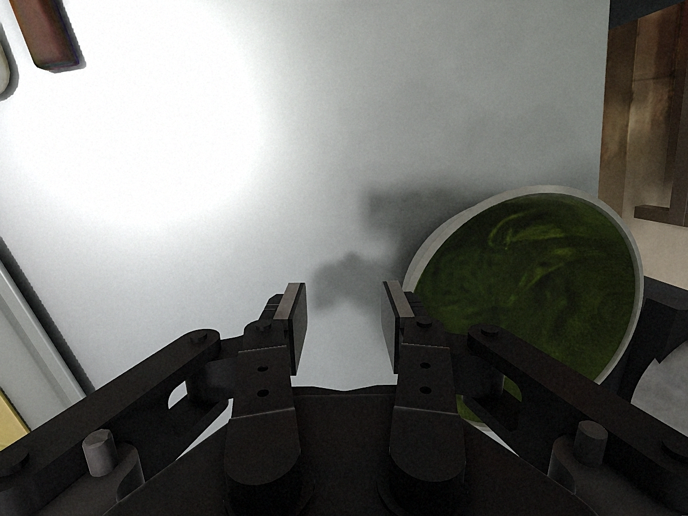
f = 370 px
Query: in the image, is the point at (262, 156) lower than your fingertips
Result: No.
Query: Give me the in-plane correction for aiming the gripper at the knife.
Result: Move 158 millimetres left and 122 millimetres up to align with the knife.
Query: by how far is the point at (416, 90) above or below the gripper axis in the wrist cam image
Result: A correction of 100 millimetres up.
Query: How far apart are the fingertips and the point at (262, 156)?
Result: 136 millimetres.
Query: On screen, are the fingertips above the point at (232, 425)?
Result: Yes.
